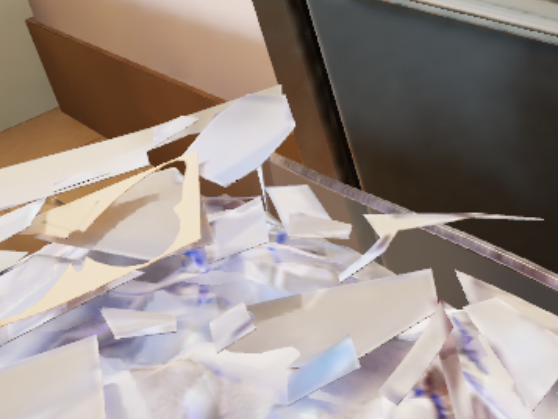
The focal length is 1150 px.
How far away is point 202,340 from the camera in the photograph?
23.6 centimetres

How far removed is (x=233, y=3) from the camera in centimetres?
212.3

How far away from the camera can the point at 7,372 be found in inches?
8.87

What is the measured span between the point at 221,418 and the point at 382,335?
0.034 meters

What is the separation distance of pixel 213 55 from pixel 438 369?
6.617ft

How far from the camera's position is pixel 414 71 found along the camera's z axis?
16.36 inches

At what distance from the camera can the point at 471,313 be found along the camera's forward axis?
0.744 ft

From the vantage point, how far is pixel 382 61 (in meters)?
0.435

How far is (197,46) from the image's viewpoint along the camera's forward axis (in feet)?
7.422

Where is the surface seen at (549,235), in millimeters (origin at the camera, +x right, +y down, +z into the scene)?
(92, 9, 385)

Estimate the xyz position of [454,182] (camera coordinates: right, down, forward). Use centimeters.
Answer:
(6.6, -1.0, 42.8)

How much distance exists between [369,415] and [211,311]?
1.77 inches

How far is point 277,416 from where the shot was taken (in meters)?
0.213

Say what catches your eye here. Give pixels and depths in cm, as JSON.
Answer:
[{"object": "loose paper scrap", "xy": [389, 227], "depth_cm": 26.3}, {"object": "cream paper offcut", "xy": [64, 216], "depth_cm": 27.2}]

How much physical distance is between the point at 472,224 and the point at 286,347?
215mm
